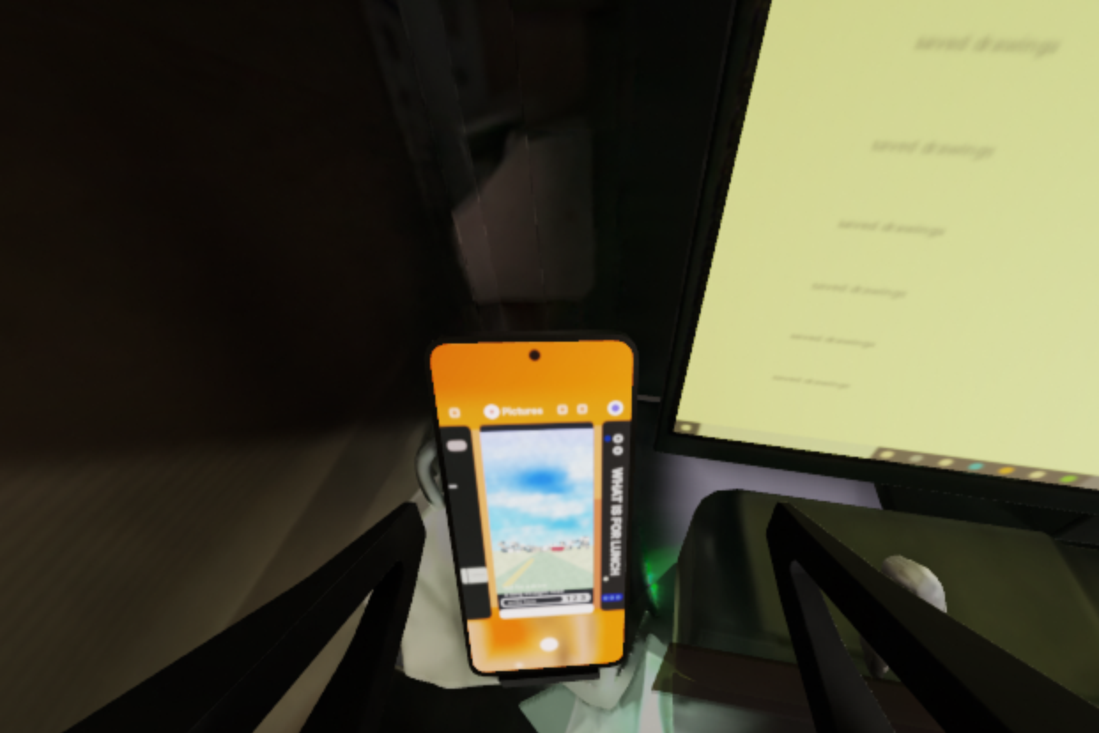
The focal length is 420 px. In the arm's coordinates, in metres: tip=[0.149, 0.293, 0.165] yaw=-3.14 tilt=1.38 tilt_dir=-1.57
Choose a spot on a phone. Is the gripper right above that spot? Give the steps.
Phone: pixel (510, 503)
Spot straight below the gripper: (599, 642)
Gap right in the picture ≈ -0.037 m
Gap up in the picture ≈ 0.033 m
Picture right, in the arm's axes = (cos(yaw), sin(yaw)) = (cos(-3.14), sin(-3.14)) = (-1.000, -0.002)
Picture up, in the arm's axes = (-sin(yaw), cos(yaw)) = (0.002, -1.000)
Move = gap right * picture right + gap up * picture up = -0.037 * (-1.000, -0.002) + 0.033 * (0.002, -1.000) = (0.037, -0.033) m
New position = tip + move = (0.149, 0.293) + (0.037, -0.033) = (0.186, 0.260) m
Length of the move = sqrt(0.037^2 + (-0.033)^2) = 0.050 m
Lined up (within 0.02 m)? 0.050 >= 0.02, so no
